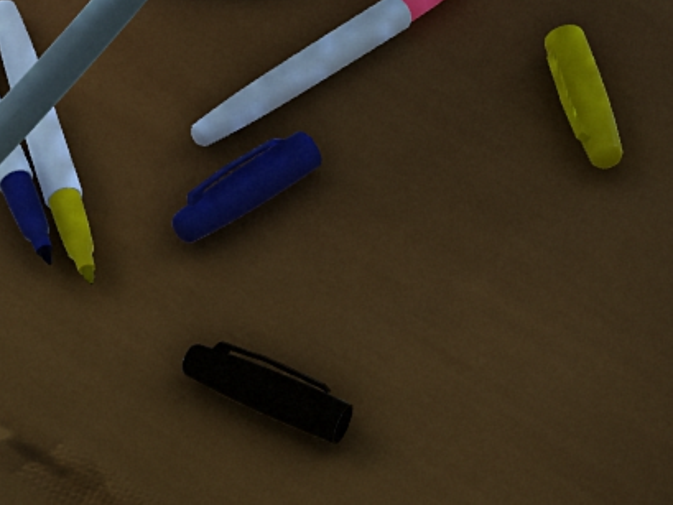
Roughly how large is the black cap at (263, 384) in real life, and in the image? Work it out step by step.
Real size: about 5.3 cm
Opposite edges: (188, 350), (348, 424)
Size in the image = sqrt((348 - 188)^2 + (424 - 350)^2) = 176 px
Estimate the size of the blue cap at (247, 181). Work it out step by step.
Real size: about 5.5 cm
Opposite edges: (172, 227), (314, 142)
Size in the image = sqrt((314 - 172)^2 + (227 - 142)^2) = 165 px
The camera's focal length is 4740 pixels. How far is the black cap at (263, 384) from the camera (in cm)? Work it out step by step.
Depth = focal length * real size / size in the image = 4740 * 5.3 / 176 = 142.7 cm
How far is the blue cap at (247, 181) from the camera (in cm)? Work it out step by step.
Depth = focal length * real size / size in the image = 4740 * 5.5 / 165 = 158.0 cm
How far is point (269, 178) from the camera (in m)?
1.49
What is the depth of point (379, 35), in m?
1.54
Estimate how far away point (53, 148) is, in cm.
149.9
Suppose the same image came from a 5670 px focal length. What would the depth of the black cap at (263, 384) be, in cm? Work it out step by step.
Depth = focal length * real size / size in the image = 5670 * 5.3 / 176 = 170.7 cm
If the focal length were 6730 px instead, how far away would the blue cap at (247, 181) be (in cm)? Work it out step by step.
Depth = focal length * real size / size in the image = 6730 * 5.5 / 165 = 224.3 cm
